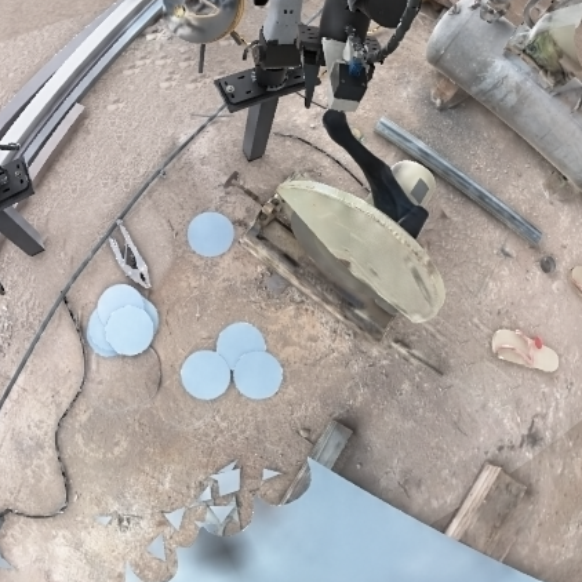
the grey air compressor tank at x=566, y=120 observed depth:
1105 millimetres
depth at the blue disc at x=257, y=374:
1075 millimetres
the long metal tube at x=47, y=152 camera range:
1059 millimetres
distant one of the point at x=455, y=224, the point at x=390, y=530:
the point at x=455, y=224
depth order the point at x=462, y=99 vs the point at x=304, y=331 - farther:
the point at x=462, y=99
